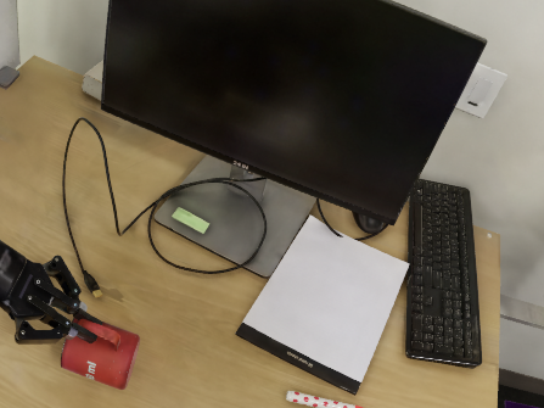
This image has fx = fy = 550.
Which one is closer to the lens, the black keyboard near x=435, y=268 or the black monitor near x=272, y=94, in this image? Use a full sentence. When the black keyboard near x=435, y=268 and the black monitor near x=272, y=94 are compared by distance to the camera, the closer is the black monitor.
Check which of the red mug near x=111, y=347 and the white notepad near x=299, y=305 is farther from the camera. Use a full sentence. Between the red mug near x=111, y=347 and the white notepad near x=299, y=305, the object deeper in the scene is the white notepad.
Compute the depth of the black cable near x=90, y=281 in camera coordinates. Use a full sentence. In camera coordinates, the black cable near x=90, y=281 has a depth of 0.875 m.
